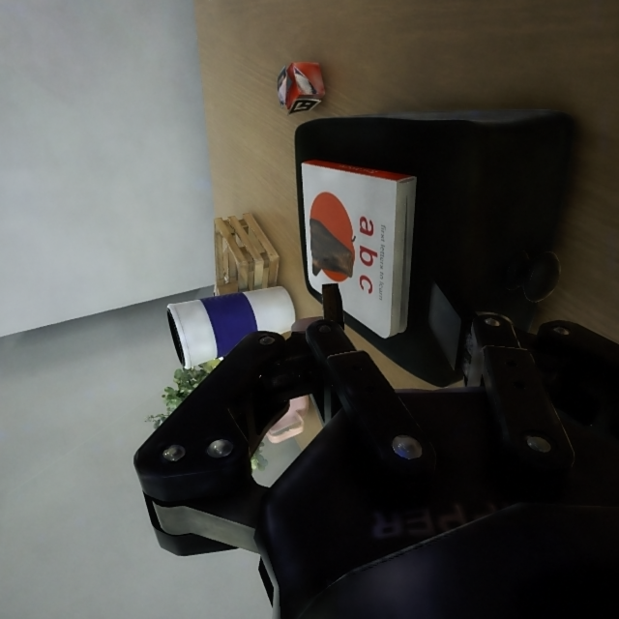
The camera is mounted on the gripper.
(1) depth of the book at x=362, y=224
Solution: It's 22.0 cm away.
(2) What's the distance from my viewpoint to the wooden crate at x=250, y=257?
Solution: About 54.7 cm from the camera.
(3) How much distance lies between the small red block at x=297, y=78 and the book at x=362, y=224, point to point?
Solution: Straight line: 20.1 cm.
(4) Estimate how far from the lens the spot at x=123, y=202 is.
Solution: It's about 80.5 cm away.
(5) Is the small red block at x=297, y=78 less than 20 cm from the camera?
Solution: nope
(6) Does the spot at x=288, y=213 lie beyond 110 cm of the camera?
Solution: nope
